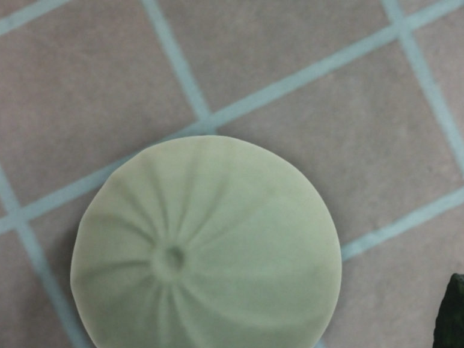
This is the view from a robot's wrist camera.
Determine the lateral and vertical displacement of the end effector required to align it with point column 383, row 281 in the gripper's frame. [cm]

Move 3.6cm to the right and 1.6cm down.

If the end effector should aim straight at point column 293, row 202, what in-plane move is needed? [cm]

That's 1.3cm to the right and 1.4cm up.

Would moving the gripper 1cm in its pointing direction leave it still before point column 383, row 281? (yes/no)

yes

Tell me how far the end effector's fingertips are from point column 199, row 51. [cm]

Roughly 6.5cm.

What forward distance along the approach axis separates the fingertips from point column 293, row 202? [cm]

That'd be 1.4cm.

